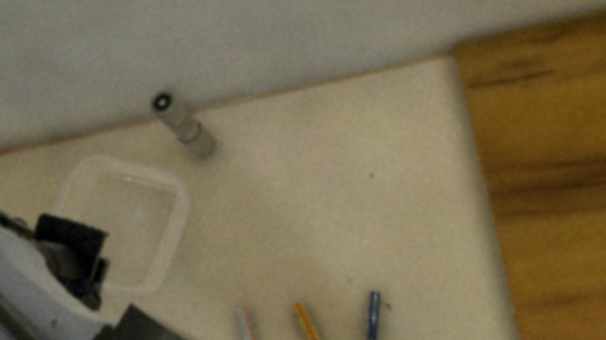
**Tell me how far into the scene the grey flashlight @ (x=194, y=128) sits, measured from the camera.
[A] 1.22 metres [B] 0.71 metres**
[B] 0.71 metres

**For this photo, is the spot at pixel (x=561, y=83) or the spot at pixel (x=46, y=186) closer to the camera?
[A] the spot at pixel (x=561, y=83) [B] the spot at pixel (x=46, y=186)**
[A] the spot at pixel (x=561, y=83)

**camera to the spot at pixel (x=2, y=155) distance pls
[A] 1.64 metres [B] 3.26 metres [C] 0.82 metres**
[C] 0.82 metres

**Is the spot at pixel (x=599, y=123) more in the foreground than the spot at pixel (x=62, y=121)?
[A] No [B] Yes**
[B] Yes

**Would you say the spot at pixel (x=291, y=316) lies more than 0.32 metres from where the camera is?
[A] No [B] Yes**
[B] Yes

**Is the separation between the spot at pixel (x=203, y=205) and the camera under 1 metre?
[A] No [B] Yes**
[B] Yes

